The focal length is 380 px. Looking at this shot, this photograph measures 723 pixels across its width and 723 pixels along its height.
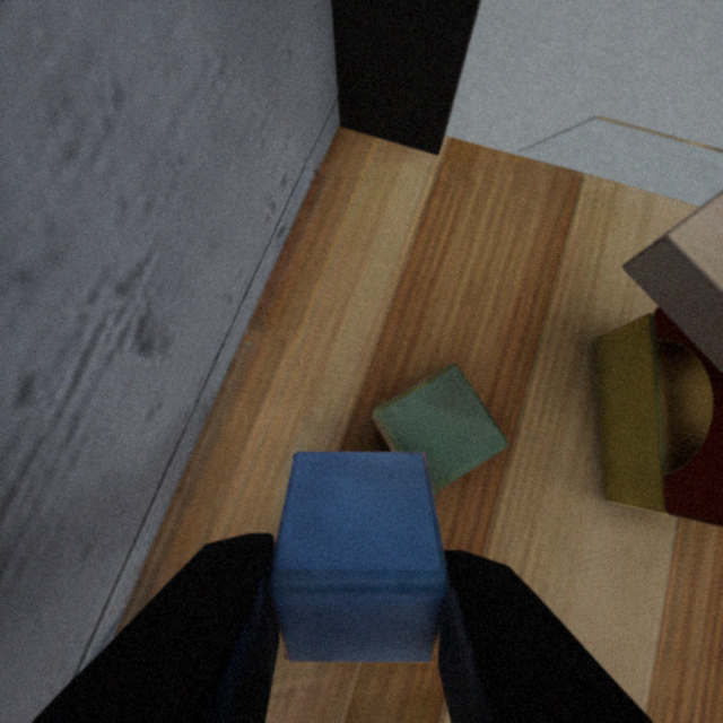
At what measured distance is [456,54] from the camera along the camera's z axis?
0.124 meters

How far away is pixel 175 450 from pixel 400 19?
155 millimetres

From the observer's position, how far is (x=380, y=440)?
14.0 centimetres

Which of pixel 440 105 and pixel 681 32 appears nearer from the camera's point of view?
pixel 440 105

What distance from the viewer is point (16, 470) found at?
6.9 cm

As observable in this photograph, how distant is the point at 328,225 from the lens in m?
0.159

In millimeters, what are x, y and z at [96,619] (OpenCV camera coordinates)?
(-78, 76, 112)

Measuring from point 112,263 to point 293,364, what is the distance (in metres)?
0.078

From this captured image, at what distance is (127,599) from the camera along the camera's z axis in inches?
5.00

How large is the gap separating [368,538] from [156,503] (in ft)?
0.298

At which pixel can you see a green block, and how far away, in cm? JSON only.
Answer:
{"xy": [435, 410], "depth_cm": 11.3}

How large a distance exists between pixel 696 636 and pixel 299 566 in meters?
0.148

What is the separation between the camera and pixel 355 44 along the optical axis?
0.432 ft

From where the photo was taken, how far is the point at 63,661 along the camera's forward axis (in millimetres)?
103

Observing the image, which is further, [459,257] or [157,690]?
[459,257]

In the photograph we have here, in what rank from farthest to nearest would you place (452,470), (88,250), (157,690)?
(452,470) → (88,250) → (157,690)

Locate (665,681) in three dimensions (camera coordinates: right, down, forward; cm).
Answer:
(9.8, 10.4, 12.3)

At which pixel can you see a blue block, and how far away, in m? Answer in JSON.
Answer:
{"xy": [377, 576], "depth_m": 0.062}

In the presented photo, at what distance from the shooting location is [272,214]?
0.136m
